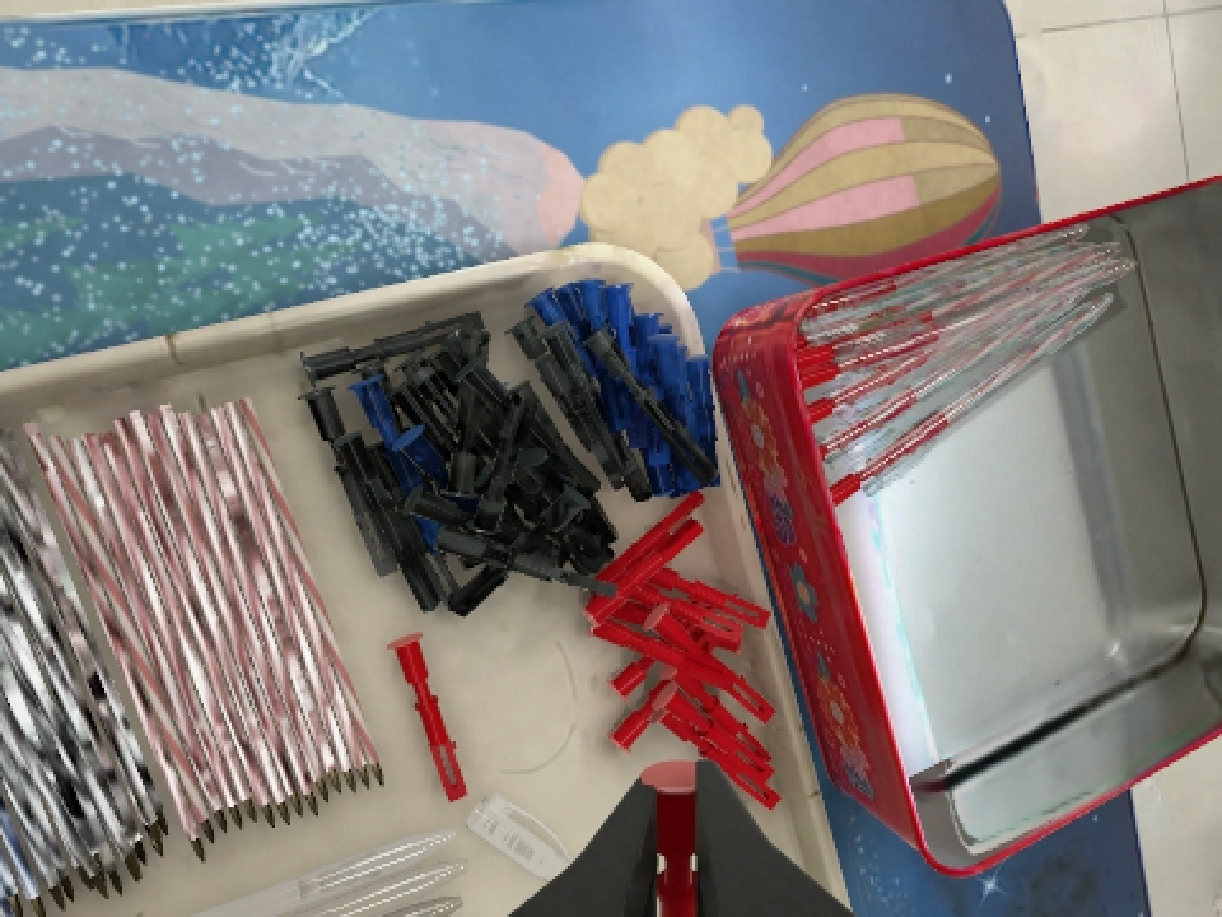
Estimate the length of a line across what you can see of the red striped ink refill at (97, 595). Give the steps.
Physical span ≈ 13.0 cm
Opposite edges: (29, 423), (204, 863)
Span in the image = √((204 - 29)² + (863 - 423)²) = 474 px
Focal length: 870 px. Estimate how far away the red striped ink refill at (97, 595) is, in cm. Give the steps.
Depth = focal length · physical span / span in the image = 870 · 13.0 / 474 = 23.9 cm
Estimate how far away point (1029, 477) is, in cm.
34.3
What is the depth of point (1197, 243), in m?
0.33
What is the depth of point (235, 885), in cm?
25.4
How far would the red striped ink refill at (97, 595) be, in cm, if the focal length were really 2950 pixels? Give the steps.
Depth = focal length · physical span / span in the image = 2950 · 13.0 / 474 = 80.9 cm
